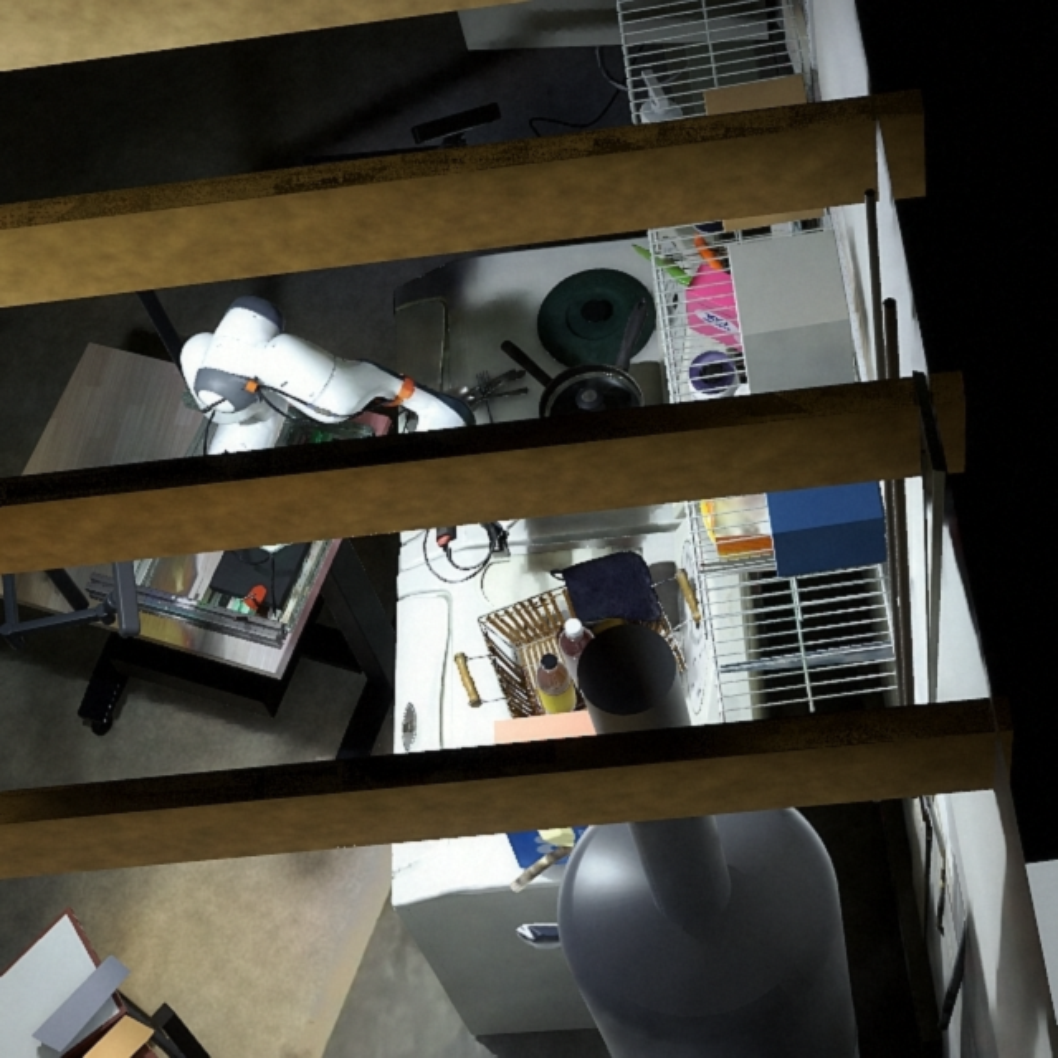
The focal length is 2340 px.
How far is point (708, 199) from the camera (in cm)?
298.6
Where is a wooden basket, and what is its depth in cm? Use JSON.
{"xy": [475, 703], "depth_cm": 423.9}
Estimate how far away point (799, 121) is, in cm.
287.2
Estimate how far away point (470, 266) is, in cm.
485.9
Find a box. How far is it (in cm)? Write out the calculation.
Location: (799, 288)
Endpoints: (739, 321), (847, 305)
Size in pixels = sqrt((847 - 739)^2 + (321 - 305)^2) = 109 px
Real size ≈ 16.9 cm
Distance = focal length * real size / size in pixels = 2340 * 16.9 / 109 = 362.8 cm
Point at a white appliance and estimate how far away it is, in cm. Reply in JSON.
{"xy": [414, 708], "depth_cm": 446.3}
